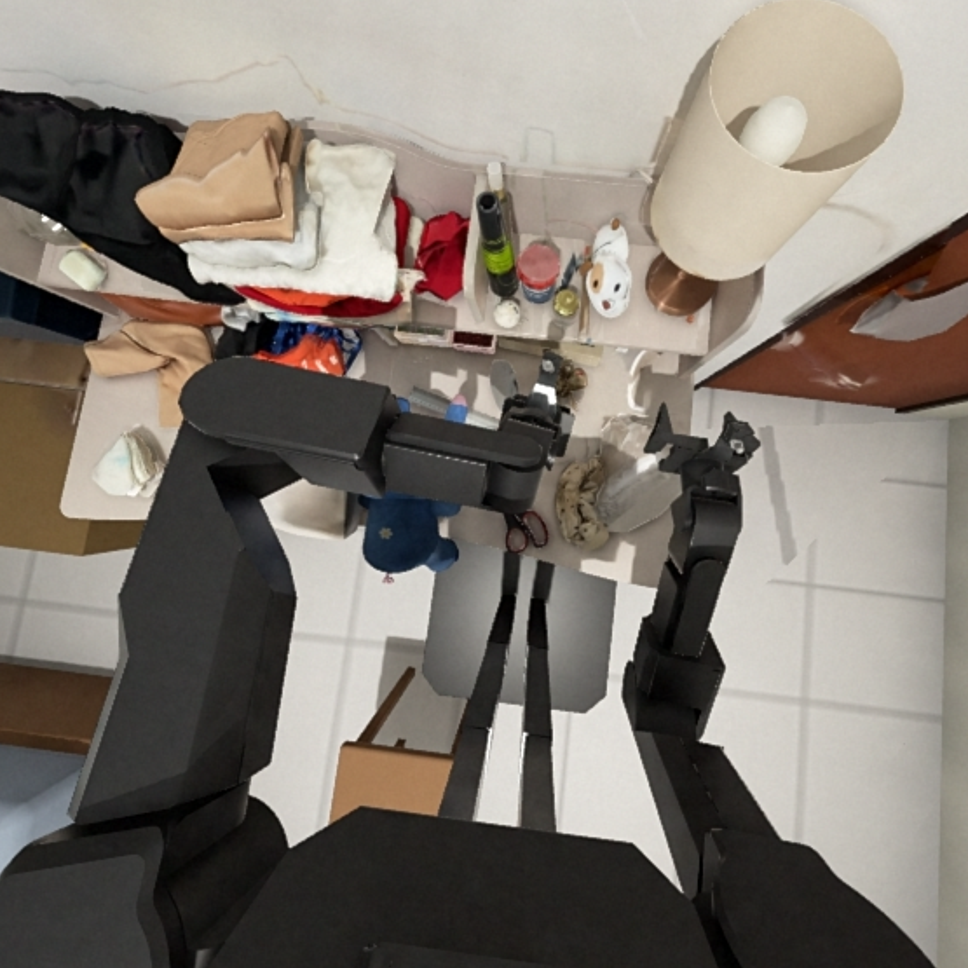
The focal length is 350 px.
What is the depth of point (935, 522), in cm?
142.3
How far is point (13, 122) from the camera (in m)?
0.458
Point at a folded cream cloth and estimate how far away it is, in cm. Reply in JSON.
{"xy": [407, 290], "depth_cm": 57.1}
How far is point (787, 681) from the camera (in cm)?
137.7
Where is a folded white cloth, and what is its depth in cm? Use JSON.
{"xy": [354, 269], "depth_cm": 49.2}
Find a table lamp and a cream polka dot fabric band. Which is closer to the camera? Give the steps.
Table lamp: at (763, 178), depth ≈ 30.8 cm
Cream polka dot fabric band: at (578, 529), depth ≈ 67.6 cm
Compare the depths: 30.8 < 67.6
Answer: table lamp
